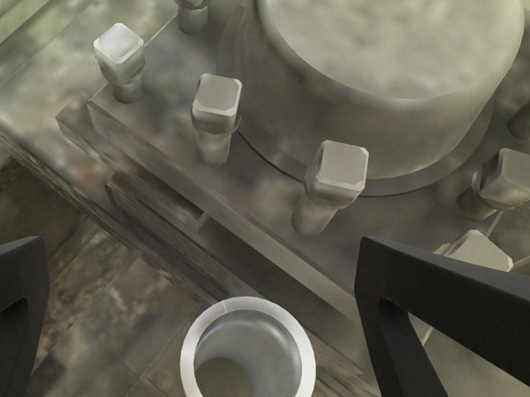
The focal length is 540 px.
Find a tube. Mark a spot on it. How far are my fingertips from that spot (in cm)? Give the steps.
Where the fingertips would meet: pixel (202, 263), depth ≈ 11.7 cm
Tube: pixel (266, 324), depth ≈ 19.4 cm
Forward = object depth - fingertip depth = 19.4 - 11.7 = 7.7 cm
Right of the fingertips ≈ 2.5 cm
Down from the fingertips ≈ 3.3 cm
Distance = √(forward² + right² + down²) = √(7.7² + 2.5² + 3.3²) = 8.7 cm
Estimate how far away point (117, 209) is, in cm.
33.1
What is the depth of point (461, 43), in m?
0.17
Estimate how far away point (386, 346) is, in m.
0.10
